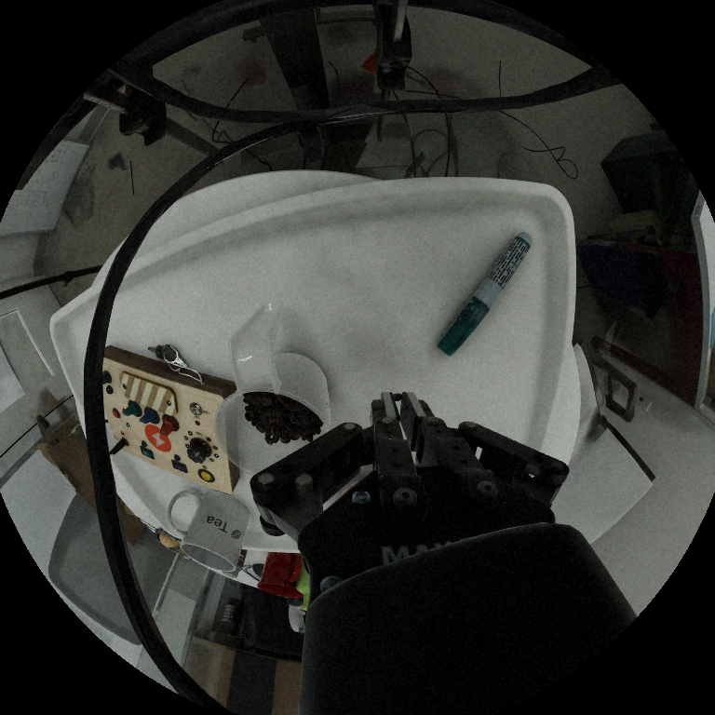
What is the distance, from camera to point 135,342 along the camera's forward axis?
0.739ft

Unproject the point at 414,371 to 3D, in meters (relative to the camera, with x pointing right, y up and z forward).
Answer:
(0.054, -0.014, 0.243)

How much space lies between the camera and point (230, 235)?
0.571 feet

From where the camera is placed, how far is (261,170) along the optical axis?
747mm

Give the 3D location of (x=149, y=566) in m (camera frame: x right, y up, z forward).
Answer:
(-0.691, -0.694, 0.473)

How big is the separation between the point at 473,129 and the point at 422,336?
41.27 inches

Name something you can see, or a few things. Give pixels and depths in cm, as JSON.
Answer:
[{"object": "measuring cup", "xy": [301, 384], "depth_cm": 17.5}, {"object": "white printed mug", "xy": [212, 525], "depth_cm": 25.8}]

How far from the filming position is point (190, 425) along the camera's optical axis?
0.229 meters

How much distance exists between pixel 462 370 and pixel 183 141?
369 millimetres

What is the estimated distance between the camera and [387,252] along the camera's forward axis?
0.663 ft

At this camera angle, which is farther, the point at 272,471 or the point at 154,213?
the point at 272,471

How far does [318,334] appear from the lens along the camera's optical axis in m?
0.228

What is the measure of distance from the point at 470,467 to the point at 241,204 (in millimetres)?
245

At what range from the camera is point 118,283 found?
4.9cm

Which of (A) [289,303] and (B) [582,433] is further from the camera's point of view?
(B) [582,433]

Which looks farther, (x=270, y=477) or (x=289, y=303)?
(x=289, y=303)

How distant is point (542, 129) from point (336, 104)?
2.932ft

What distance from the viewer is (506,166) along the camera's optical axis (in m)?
0.730
